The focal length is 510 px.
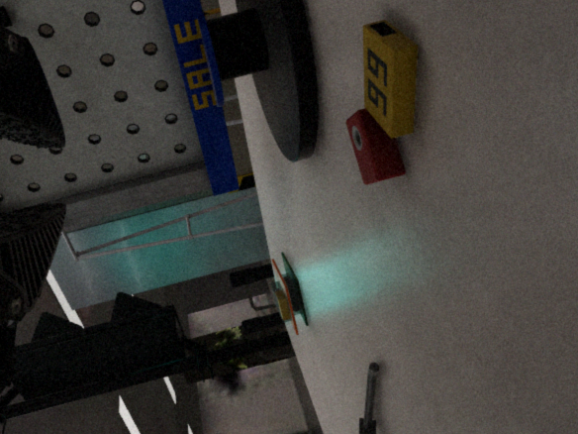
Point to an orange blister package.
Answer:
[279, 297]

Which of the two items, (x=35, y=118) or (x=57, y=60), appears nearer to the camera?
(x=35, y=118)

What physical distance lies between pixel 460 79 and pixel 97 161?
254 millimetres

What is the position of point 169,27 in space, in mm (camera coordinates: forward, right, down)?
(255, -63, -100)

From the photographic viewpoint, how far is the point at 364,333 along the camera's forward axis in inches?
11.67

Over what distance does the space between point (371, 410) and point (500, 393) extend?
0.17 meters

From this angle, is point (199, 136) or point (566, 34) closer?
point (566, 34)

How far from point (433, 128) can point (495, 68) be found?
3.5 centimetres

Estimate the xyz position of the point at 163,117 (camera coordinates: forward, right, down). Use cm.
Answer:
(30.8, -7.9, -6.3)

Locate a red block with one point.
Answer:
(381, 166)

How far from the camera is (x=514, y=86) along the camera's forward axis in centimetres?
10.4

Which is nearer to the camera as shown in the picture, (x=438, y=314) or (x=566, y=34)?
(x=566, y=34)

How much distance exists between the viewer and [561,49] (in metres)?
0.09

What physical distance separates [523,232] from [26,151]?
11.01 inches

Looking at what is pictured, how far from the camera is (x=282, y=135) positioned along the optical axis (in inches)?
12.15

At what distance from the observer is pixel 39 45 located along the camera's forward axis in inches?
9.86

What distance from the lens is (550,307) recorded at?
11.6cm

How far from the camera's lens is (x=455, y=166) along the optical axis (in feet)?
0.45

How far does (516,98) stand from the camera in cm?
10.5

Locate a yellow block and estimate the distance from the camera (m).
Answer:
(391,48), 0.135 m
